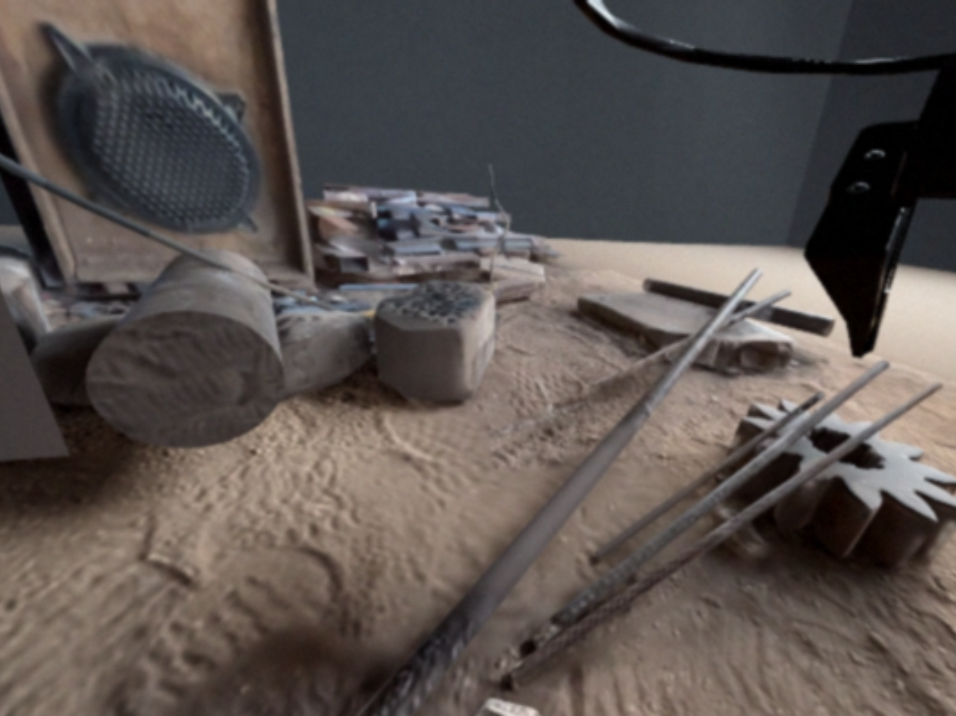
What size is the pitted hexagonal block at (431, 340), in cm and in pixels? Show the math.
Physical size: about 16.6 cm
Opposite edges: (374, 340), (492, 340)
Apparent size = 492 - 374 = 118 px
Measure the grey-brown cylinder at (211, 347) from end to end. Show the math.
Physical size: about 18.4 cm
Opposite edges: (134, 438), (263, 287)
Apparent size = sqrt((263 - 134)^2 + (438 - 287)^2) = 199 px
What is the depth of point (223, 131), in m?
0.604
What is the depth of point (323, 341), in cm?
46.4
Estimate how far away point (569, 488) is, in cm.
33.5
